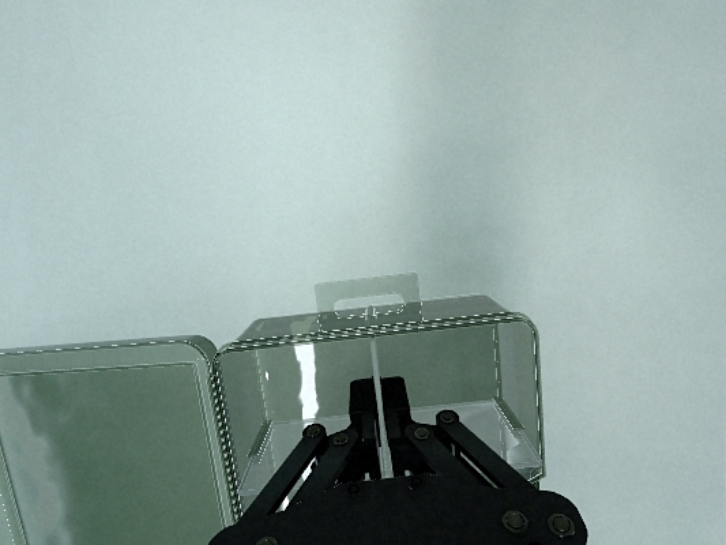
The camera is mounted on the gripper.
Could you estimate how far the short clear divider @ (x=376, y=374) is from the camera? Spell it out. One hundred fifty-five millimetres.
If I'm looking through this camera, how far away is the point at (x=677, y=431)? Spell it out. Two hundred twelve millimetres.
What is the Euclidean distance between the short clear divider @ (x=376, y=374) and the point at (x=488, y=262)? Spell it out. Seventy-seven millimetres.
What's the depth to the point at (x=49, y=281)? Spell it out. Two hundred one millimetres.
